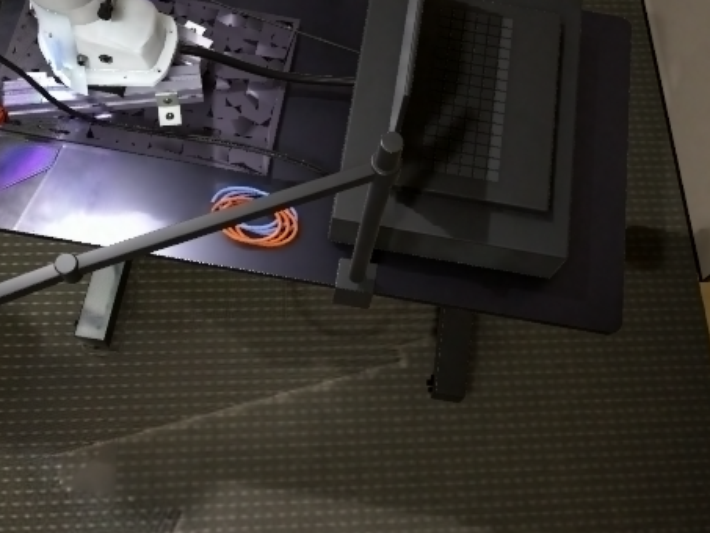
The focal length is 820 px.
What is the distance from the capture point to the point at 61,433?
186.6 centimetres

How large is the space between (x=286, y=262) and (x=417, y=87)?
33.8cm

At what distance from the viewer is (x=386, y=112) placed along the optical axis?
127.0cm

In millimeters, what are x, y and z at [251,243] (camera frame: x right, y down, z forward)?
(-160, -35, 1270)

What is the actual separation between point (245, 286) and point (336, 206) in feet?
2.858

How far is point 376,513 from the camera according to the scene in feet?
6.138

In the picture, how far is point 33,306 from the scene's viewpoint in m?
1.963

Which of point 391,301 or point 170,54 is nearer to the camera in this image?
point 170,54

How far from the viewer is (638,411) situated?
2.015 meters

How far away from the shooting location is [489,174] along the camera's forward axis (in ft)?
4.009

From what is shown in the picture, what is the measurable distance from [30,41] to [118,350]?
2.709 ft

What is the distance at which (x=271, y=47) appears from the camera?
1382 mm

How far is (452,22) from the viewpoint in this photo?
1.313 m

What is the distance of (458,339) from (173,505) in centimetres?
75.0

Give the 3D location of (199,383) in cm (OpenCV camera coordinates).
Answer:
(-36.5, 27.4, 193.6)

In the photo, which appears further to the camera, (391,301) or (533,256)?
(391,301)

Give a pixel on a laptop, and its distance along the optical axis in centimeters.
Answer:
[452,91], 126.7 centimeters

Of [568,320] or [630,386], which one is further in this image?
[630,386]
